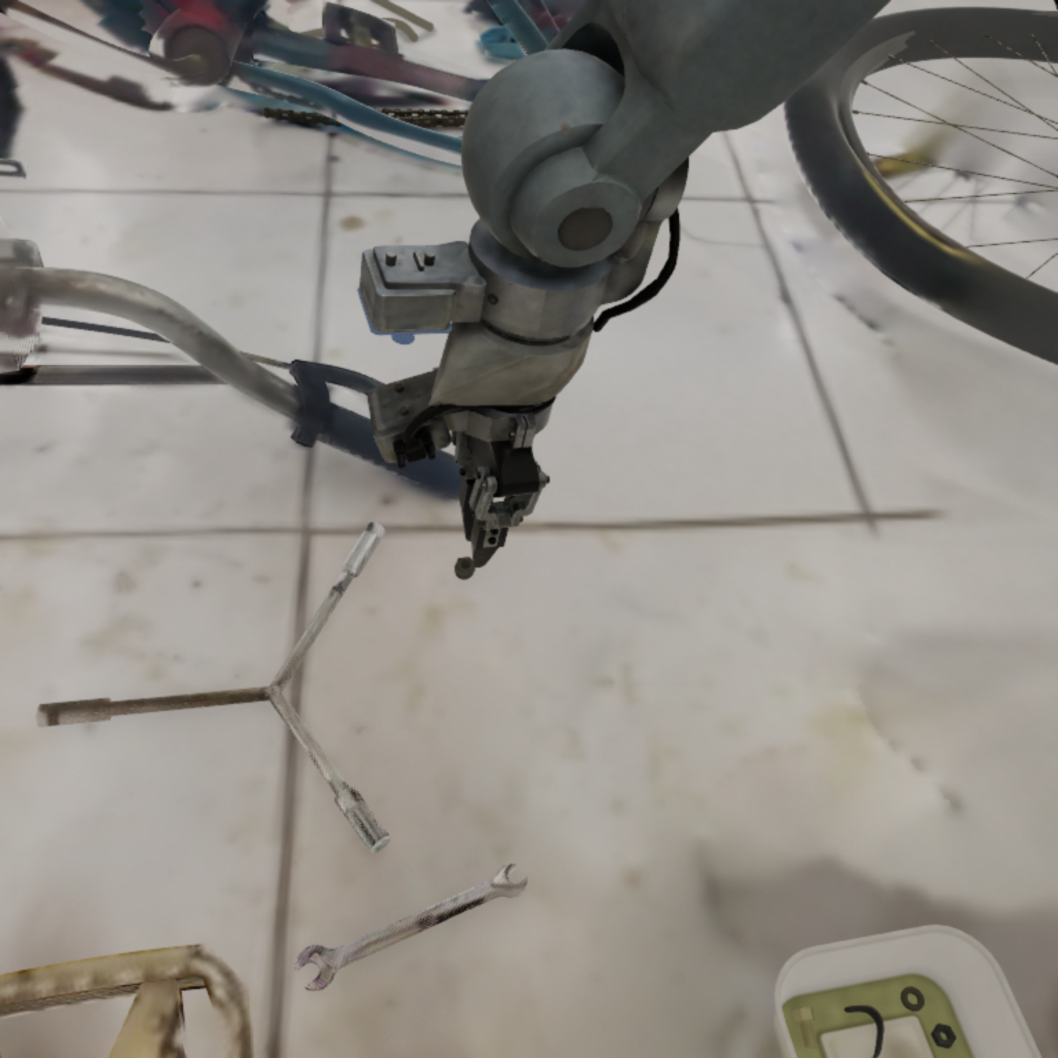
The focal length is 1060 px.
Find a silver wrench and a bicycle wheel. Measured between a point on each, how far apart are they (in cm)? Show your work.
Silver wrench: pixel (453, 905), depth ≈ 61.4 cm
Bicycle wheel: pixel (816, 131), depth ≈ 102.9 cm
Difference in the image plane ≈ 68.3 cm
Depth difference = 102.9 − 61.4 = 41.5 cm
Straight-line distance = √(difference in the image plane² + depth difference²) = √(68.3² + 41.5²) = 79.9 cm
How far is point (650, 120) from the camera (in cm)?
45.7
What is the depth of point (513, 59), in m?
1.236
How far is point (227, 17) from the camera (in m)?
0.919
